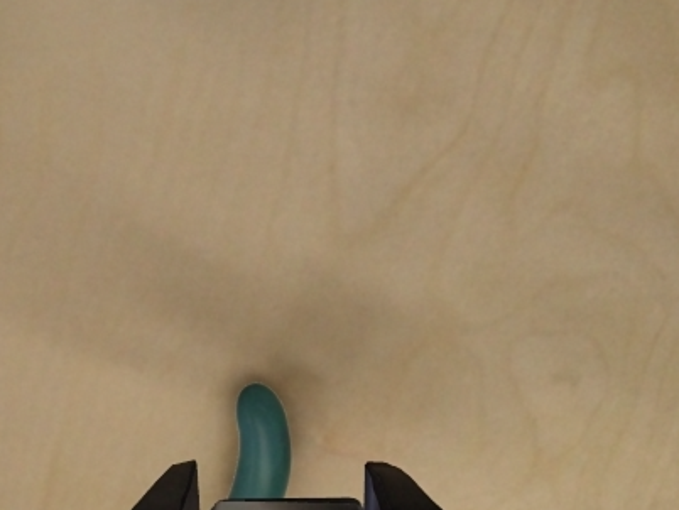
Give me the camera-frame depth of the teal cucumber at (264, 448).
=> 24.1 centimetres
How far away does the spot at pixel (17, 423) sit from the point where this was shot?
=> 25.7 centimetres
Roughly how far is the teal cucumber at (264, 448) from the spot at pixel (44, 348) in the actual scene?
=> 10.2 centimetres
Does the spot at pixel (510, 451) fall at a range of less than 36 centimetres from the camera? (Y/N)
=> Y
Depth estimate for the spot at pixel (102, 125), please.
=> 25.2 centimetres
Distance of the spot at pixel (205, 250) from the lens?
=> 25.9 centimetres
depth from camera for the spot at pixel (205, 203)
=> 25.8 centimetres
